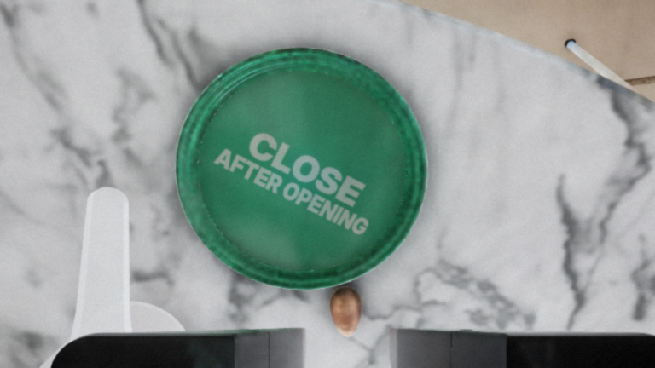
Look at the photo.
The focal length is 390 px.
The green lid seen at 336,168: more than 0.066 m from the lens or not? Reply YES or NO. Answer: YES
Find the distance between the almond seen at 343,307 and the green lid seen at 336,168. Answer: 0.054 m
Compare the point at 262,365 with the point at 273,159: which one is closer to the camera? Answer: The point at 262,365
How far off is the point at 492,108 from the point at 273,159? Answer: 0.078 m
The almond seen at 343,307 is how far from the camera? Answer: 0.150 m
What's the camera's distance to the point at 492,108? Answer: 0.135 m
